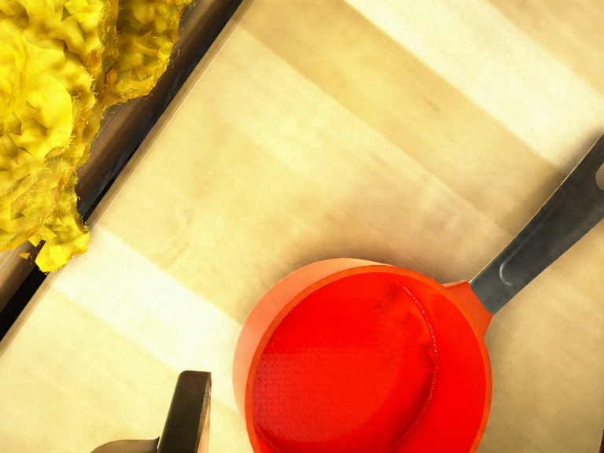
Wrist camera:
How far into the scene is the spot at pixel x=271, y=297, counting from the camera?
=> Its depth is about 8.2 inches.
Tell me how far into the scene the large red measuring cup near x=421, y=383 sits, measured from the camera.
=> About 9.2 inches.
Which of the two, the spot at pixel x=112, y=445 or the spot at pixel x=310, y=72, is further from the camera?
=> The spot at pixel x=310, y=72 is further away.
